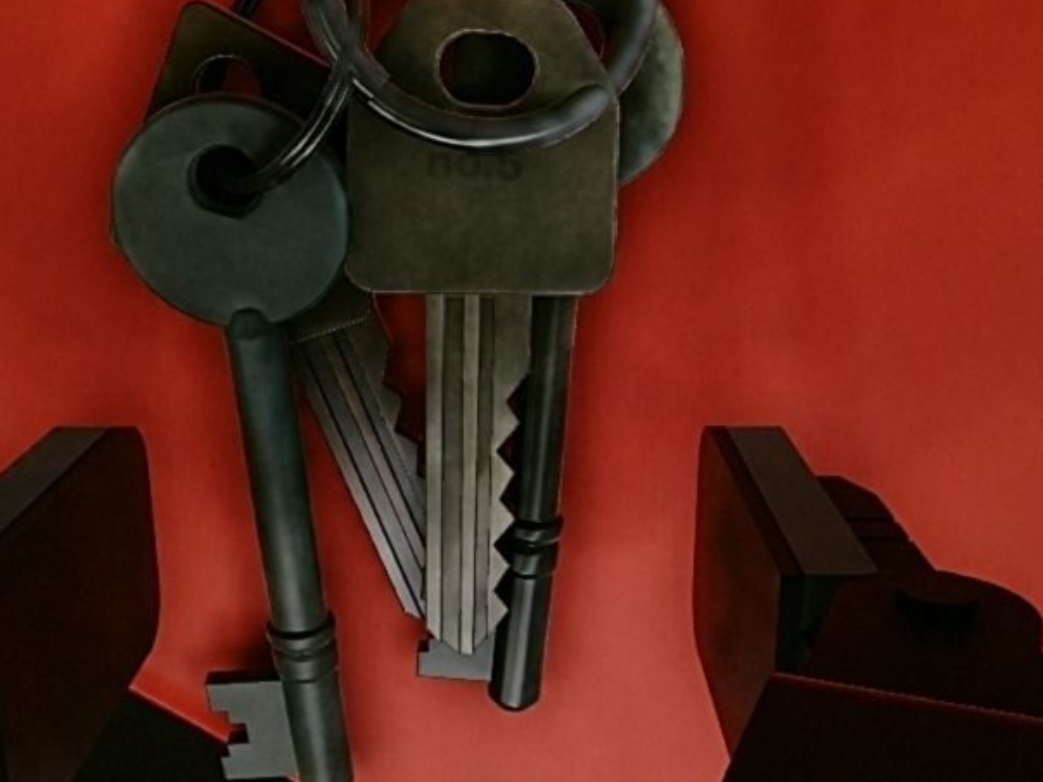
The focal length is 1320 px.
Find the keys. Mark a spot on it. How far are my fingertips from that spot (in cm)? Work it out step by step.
Where the fingertips would meet: at (421, 540), depth ≈ 12.1 cm
Keys: at (194, 218), depth ≈ 11.5 cm
Ahead = object depth - fingertip depth = 11.5 - 12.1 = -0.6 cm
Right of the fingertips ≈ -1.9 cm
Down from the fingertips ≈ -2.8 cm
Straight-line distance = sqrt(ahead^2 + right^2 + down^2) = sqrt((-0.6)^2 + (-1.9)^2 + (-2.8)^2) = 3.4 cm
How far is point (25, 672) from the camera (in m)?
0.094
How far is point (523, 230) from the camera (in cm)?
11.8
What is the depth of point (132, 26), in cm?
12.3
